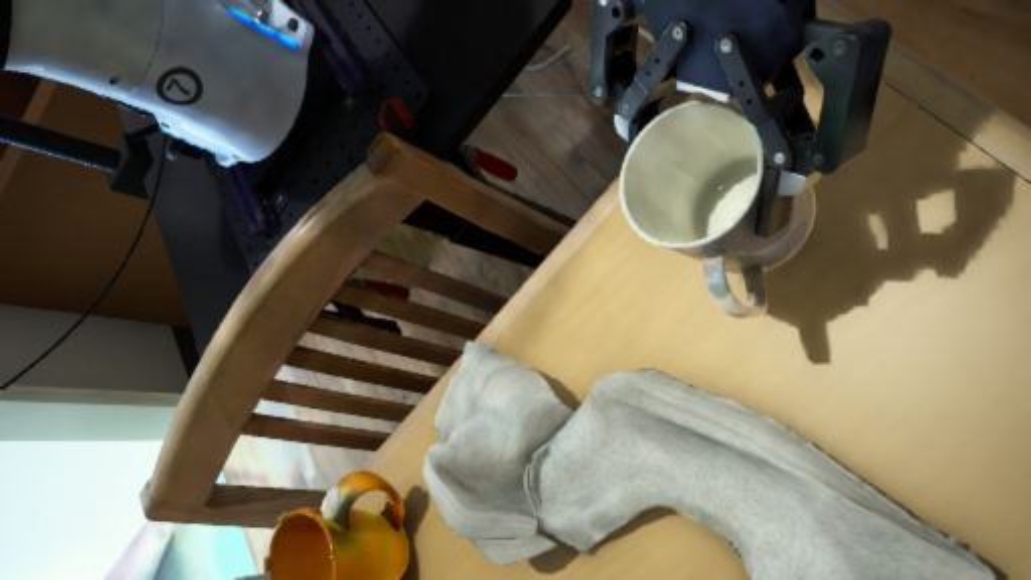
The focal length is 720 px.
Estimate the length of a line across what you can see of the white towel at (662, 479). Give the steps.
Real span ≈ 30.1 cm
Edge pixels: (434, 445), (913, 518)
Span in the image = √((913 - 434)² + (518 - 445)²) = 485 px
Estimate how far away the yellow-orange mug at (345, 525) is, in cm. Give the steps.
Real span ≈ 10.2 cm
Edge pixels: (277, 525), (402, 525)
Span in the image = 402 - 277 = 125 px
Depth = focal length · real span / span in the image = 720 · 10.2 / 125 = 58.8 cm
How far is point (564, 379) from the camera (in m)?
0.554
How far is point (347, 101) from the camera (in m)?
0.746
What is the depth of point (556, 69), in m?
1.624
